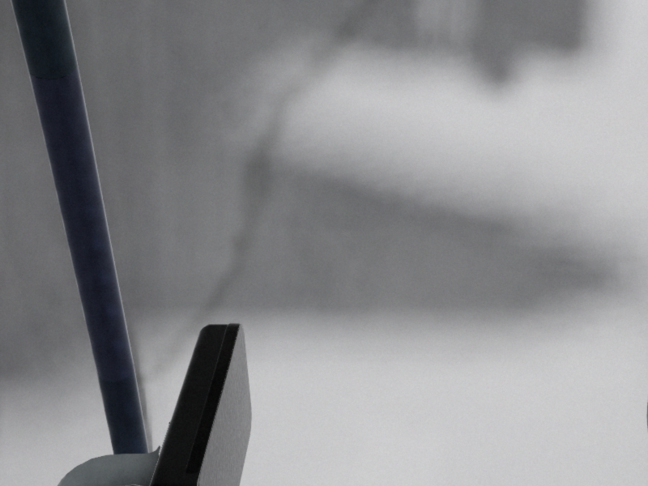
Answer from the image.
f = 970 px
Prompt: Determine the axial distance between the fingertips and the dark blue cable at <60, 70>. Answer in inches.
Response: 1.4 in

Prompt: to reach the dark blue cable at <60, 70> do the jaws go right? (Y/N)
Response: N

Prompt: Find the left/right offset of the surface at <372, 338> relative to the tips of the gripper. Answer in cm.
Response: left 1.8 cm

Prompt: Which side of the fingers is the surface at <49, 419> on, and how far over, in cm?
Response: left 11.5 cm

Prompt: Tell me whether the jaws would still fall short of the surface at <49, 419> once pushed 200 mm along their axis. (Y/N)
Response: N

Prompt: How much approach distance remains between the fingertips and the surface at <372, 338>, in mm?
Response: 91 mm

